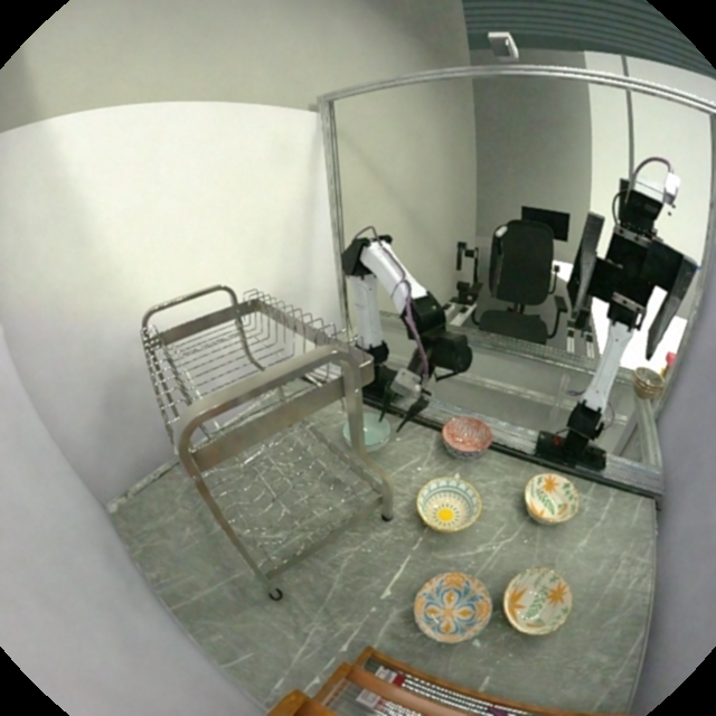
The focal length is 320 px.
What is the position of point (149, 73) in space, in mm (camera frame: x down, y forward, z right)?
(-706, 430, -518)

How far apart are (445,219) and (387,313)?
118.6cm

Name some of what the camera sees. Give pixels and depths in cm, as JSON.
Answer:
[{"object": "silver metal dish rack", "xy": [329, 348], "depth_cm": 30.8}, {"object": "white bowl", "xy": [539, 595], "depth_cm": 36.5}, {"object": "patterned bowl", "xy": [472, 442], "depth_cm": 71.0}]

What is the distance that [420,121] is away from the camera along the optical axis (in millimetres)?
1512

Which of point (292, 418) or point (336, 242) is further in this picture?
point (336, 242)

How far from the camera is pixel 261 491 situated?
25.00 inches

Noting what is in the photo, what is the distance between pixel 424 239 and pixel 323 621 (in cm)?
199.4

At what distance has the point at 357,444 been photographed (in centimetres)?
39.3

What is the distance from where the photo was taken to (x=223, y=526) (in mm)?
283

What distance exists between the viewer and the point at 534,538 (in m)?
0.477

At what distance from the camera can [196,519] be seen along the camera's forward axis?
22.02 inches

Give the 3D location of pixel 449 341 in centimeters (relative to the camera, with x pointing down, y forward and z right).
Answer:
(-3.0, 57.4, 17.0)

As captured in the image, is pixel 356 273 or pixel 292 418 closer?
pixel 292 418

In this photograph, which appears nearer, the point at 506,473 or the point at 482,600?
the point at 482,600

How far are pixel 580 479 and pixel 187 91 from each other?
1.382 meters

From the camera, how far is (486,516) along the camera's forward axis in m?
0.543

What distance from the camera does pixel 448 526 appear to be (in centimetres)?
52.6

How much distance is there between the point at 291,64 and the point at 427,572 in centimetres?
146.2
